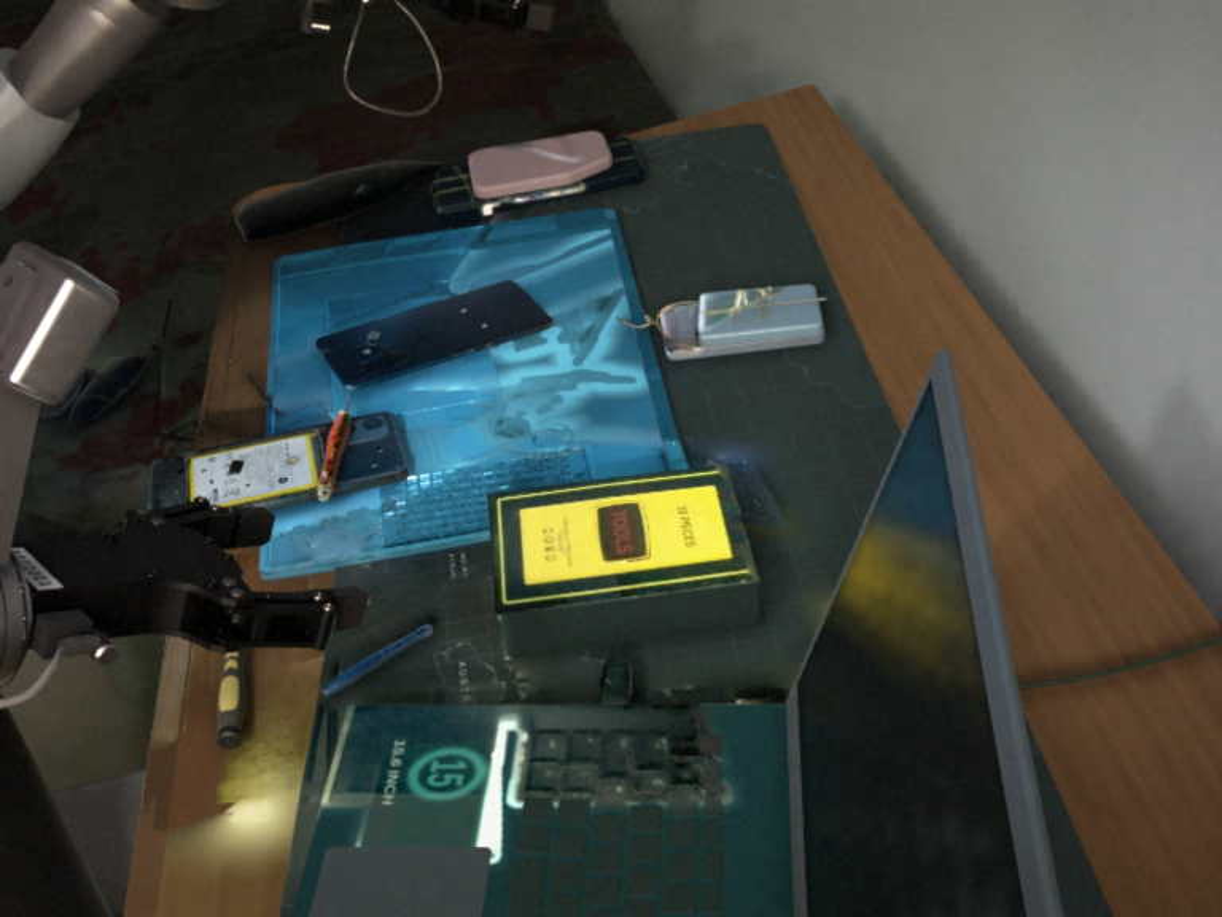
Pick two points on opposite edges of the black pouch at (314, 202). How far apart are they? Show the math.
Physical size ≈ 18.9 cm
Edge pixels: (240, 227), (436, 162)
Apparent size = √((436 - 240)² + (227 - 162)²) = 206 px
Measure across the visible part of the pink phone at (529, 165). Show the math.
Physical size ≈ 12.4 cm
Edge pixels: (471, 176), (610, 152)
Apparent size = √((610 - 471)² + (176 - 152)²) = 141 px
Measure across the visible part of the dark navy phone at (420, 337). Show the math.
Physical size ≈ 16.7 cm
Edge pixels: (329, 366), (534, 302)
Apparent size = √((534 - 329)² + (366 - 302)²) = 215 px
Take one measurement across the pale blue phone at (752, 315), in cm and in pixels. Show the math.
Physical size ≈ 9.1 cm
Edge pixels: (696, 320), (821, 309)
Apparent size = √((821 - 696)² + (320 - 309)²) = 125 px
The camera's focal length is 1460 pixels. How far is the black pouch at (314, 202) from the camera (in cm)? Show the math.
Depth = focal length · physical size / apparent size = 1460 · 18.9 / 206 = 134.0 cm
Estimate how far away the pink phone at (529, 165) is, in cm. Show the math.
Depth = focal length · physical size / apparent size = 1460 · 12.4 / 141 = 128.4 cm
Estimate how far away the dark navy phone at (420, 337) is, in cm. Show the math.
Depth = focal length · physical size / apparent size = 1460 · 16.7 / 215 = 113.4 cm
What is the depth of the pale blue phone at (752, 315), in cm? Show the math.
Depth = focal length · physical size / apparent size = 1460 · 9.1 / 125 = 106.3 cm
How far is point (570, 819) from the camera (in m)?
0.719
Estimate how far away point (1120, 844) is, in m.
0.709
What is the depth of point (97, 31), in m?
1.083
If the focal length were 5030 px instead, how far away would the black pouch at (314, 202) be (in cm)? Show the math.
Depth = focal length · physical size / apparent size = 5030 · 18.9 / 206 = 461.5 cm
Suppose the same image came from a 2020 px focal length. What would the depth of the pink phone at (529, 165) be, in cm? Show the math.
Depth = focal length · physical size / apparent size = 2020 · 12.4 / 141 = 177.6 cm
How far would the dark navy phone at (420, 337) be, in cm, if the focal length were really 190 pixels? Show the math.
Depth = focal length · physical size / apparent size = 190 · 16.7 / 215 = 14.8 cm
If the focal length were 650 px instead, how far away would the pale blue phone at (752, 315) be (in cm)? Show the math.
Depth = focal length · physical size / apparent size = 650 · 9.1 / 125 = 47.3 cm
